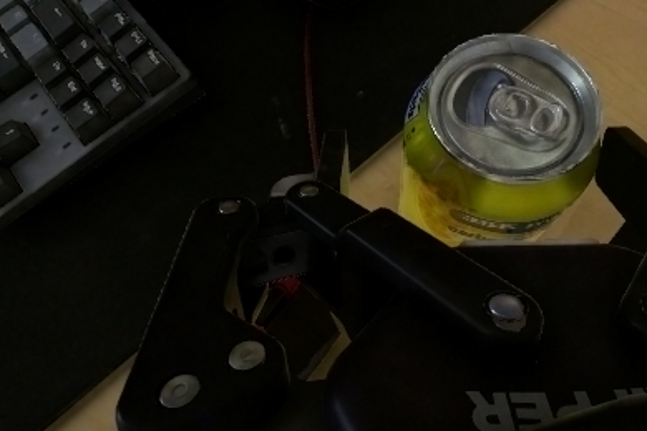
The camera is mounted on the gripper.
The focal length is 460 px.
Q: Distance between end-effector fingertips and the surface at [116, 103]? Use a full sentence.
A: The distance separating the surface at [116, 103] from the fingertips is 19.2 centimeters.
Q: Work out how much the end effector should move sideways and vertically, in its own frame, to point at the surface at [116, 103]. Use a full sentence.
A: It's 17.3 centimeters to the left and 1.8 centimeters down in the gripper's frame.
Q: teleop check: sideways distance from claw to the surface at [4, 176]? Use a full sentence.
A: With respect to the gripper tips, the lateral displacement of the surface at [4, 176] is 22.6 centimeters to the left.
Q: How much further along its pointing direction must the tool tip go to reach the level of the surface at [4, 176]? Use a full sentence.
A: Projected onto the approach axis, the distance from the fingertips to the surface at [4, 176] comes to 5.6 centimeters.
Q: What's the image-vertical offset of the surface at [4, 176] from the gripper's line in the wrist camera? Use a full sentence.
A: The gripper's vertical error to the surface at [4, 176], expressed in its own frame, is 4.8 centimeters down.
